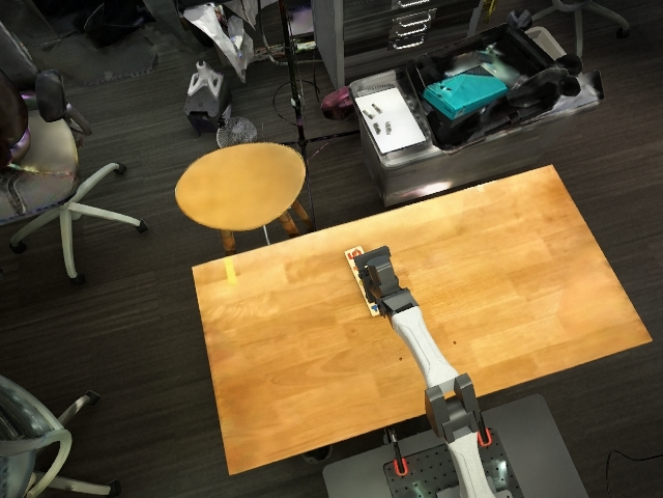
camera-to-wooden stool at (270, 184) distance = 1.44 m
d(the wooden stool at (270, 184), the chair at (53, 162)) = 0.99 m
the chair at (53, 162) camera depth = 1.80 m
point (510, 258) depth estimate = 1.35 m
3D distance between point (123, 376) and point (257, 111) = 1.55 m
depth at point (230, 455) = 1.18 m
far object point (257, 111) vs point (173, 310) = point (257, 111)
